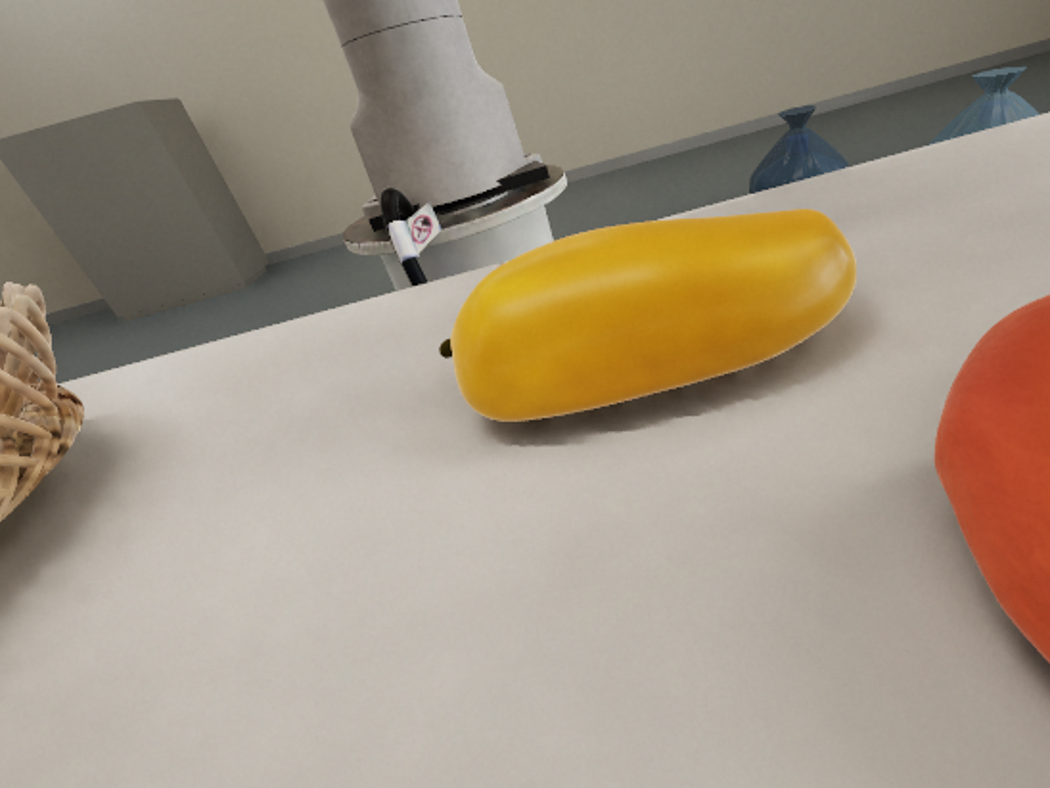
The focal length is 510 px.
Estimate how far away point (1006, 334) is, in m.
0.079
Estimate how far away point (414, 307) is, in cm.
26.1
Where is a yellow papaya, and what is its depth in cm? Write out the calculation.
Pixel: (654, 278)
Edge pixels: (444, 356), (854, 254)
Size in pixels = √((854 − 444)² + (356 − 254)²) = 422 px
Actual size ≈ 11.8 cm
Distance from the camera = focal length × actual size / size in pixels = 510 × 11.8 / 422 = 14.3 cm
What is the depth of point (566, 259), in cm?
14.4
